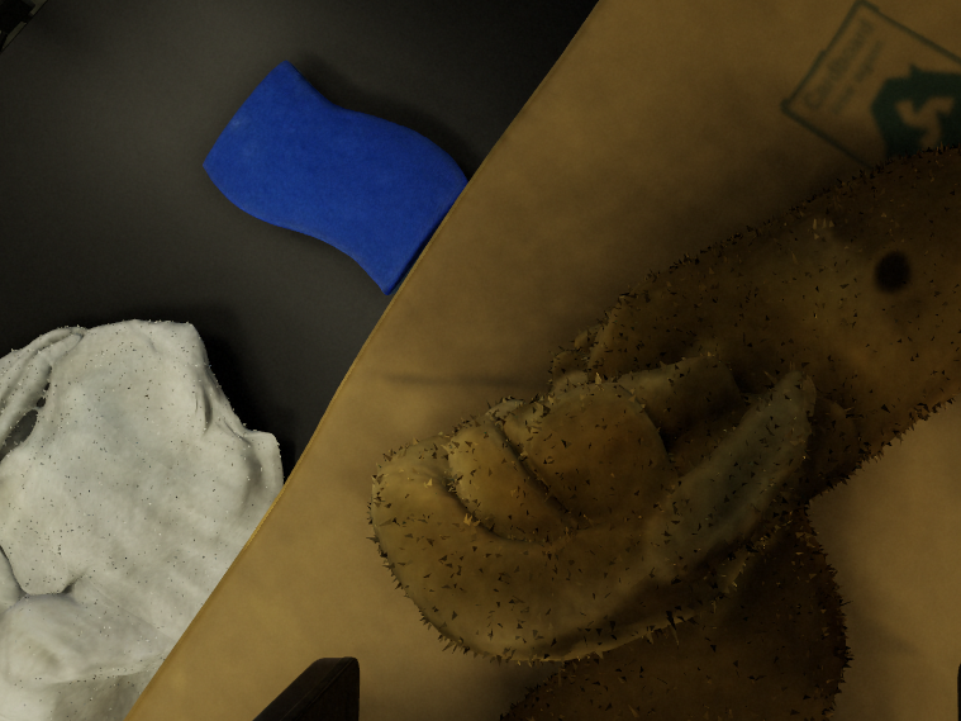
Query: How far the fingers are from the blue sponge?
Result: 34.1 centimetres.
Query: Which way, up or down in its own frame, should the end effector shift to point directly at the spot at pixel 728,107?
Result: Up.
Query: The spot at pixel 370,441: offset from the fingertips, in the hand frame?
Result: 5.4 centimetres to the left, 3.8 centimetres up and 2.8 centimetres forward.
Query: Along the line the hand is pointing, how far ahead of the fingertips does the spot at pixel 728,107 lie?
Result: 2.6 centimetres.
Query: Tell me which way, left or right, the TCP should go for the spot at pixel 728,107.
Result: Right.
